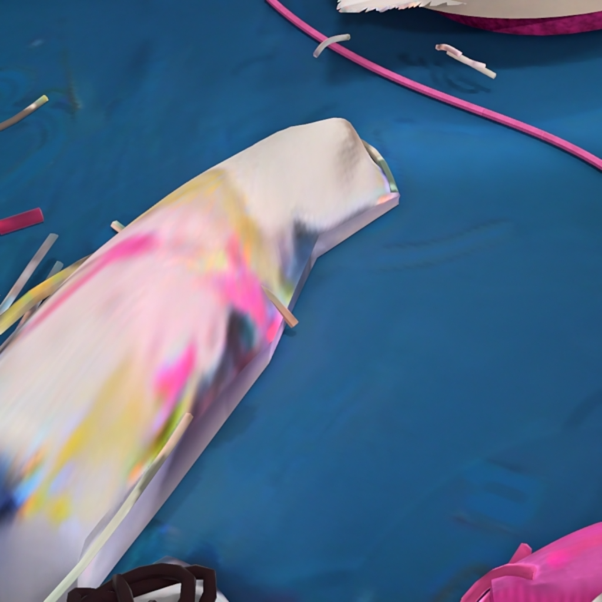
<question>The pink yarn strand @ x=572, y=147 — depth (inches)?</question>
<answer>20.4in</answer>
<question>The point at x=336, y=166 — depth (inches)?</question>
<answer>20.4in</answer>
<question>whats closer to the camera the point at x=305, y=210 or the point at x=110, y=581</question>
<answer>the point at x=110, y=581</answer>
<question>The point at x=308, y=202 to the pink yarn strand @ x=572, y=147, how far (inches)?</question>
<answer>3.1in</answer>
